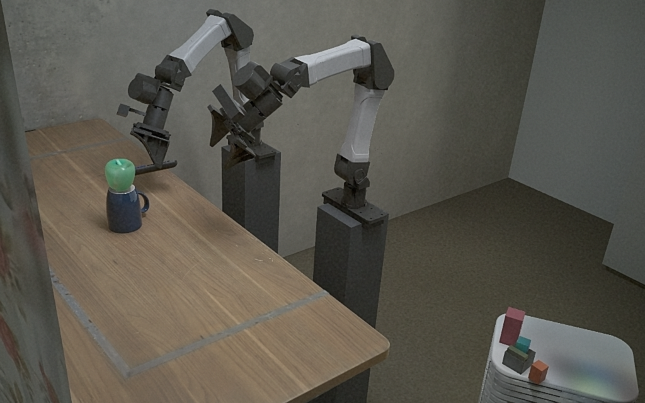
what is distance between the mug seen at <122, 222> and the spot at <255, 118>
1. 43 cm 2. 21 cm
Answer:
1
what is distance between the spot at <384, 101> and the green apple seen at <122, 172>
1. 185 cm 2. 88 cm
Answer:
1
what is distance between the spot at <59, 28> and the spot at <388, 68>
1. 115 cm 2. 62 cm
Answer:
1
